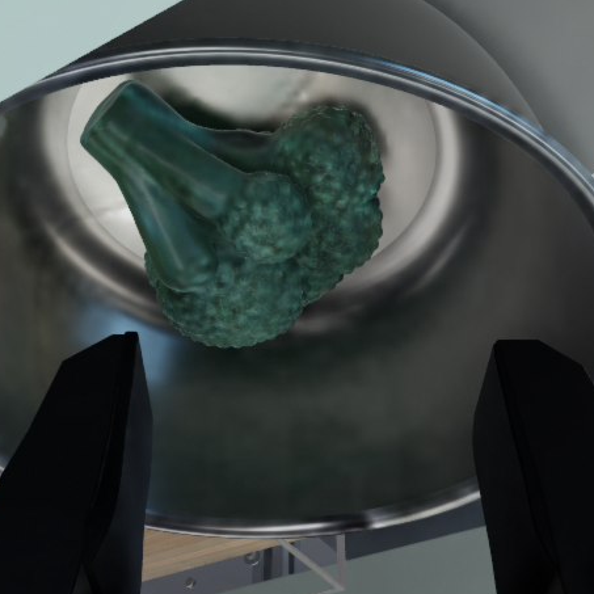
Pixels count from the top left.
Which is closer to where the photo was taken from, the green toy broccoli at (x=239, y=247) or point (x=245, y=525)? The green toy broccoli at (x=239, y=247).
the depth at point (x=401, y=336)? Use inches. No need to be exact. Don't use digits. Eight inches.
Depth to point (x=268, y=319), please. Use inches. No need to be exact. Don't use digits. Six inches.
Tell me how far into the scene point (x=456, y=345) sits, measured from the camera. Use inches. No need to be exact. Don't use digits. Seven inches.
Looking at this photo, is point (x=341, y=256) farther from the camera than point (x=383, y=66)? Yes.
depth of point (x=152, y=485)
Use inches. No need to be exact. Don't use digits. Seven inches.
